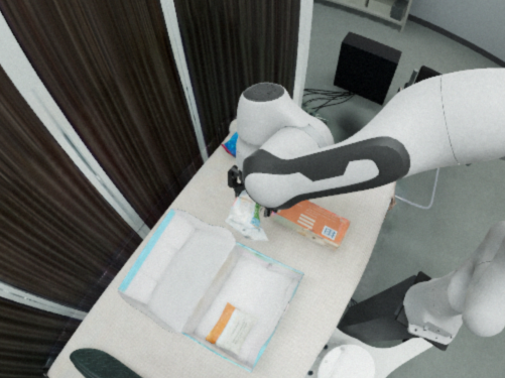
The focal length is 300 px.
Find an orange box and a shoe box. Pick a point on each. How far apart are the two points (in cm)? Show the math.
Orange box: pixel (308, 220), depth ~ 82.1 cm
Shoe box: pixel (205, 272), depth ~ 73.8 cm
Offset in the image plane ~ 31.3 cm
Depth offset = 82.1 - 73.8 = 8.3 cm
Straight-line distance = sqrt(offset in the image plane**2 + depth offset**2) = sqrt(31.3**2 + 8.3**2) = 32.4 cm
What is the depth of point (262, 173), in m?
0.410
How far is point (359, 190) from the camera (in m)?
0.340
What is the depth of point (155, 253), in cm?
80.2
